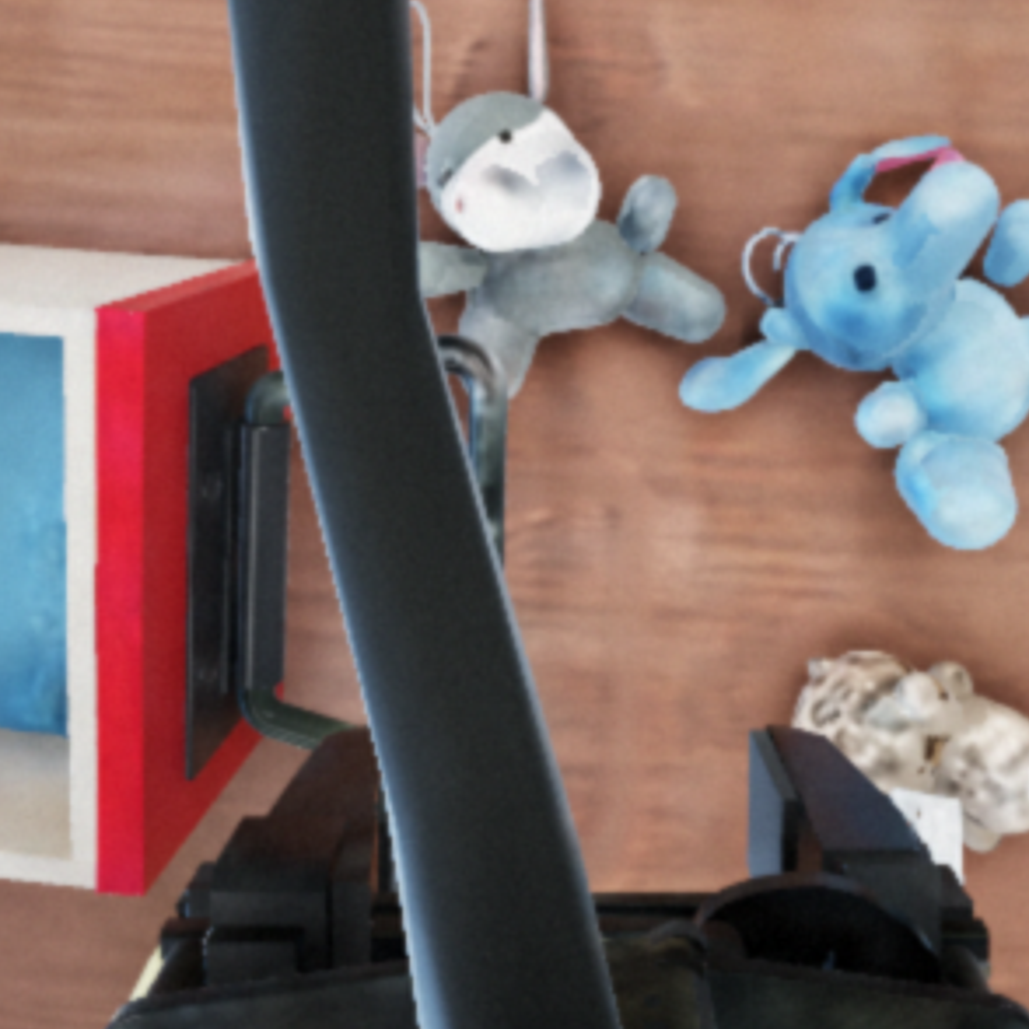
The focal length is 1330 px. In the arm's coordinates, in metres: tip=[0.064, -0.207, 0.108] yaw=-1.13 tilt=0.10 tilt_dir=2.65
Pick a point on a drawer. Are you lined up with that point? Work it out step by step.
Drawer: at (190, 425)
Where the gripper would land: (620, 548)
Gap right in the image ~ -0.081 m
Gap up in the image ~ 0.045 m
Image right, in the arm's axes = (cos(yaw), sin(yaw)) = (cos(-1.13), sin(-1.13)) = (0.427, -0.904)
Image up, in the arm's axes = (-sin(yaw), cos(yaw)) = (0.904, 0.427)
Move = gap right * image right + gap up * image up = -0.081 * (0.427, -0.904) + 0.045 * (0.904, 0.427) = (0.006, 0.092) m
Target = tip + move = (0.064, -0.207) + (0.006, 0.092) = (0.070, -0.115) m
Length of the move = sqrt(0.006**2 + 0.092**2) = 0.092 m
Lined up (within 0.02 m)? 0.092 >= 0.02, so no
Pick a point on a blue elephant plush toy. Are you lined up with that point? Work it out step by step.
Blue elephant plush toy: at (894, 295)
Where the gripper would land: (620, 548)
Gap right in the image ~ 0.057 m
Gap up in the image ~ 0.067 m
Image right, in the arm's axes = (cos(yaw), sin(yaw)) = (cos(-1.13), sin(-1.13)) = (0.427, -0.904)
Image up, in the arm's axes = (-sin(yaw), cos(yaw)) = (0.904, 0.427)
Move = gap right * image right + gap up * image up = 0.057 * (0.427, -0.904) + 0.067 * (0.904, 0.427) = (0.085, -0.023) m
Target = tip + move = (0.064, -0.207) + (0.085, -0.023) = (0.149, -0.230) m
Length of the move = sqrt(0.085**2 + (-0.023)**2) = 0.088 m
Lined up (within 0.02 m)? 0.088 >= 0.02, so no
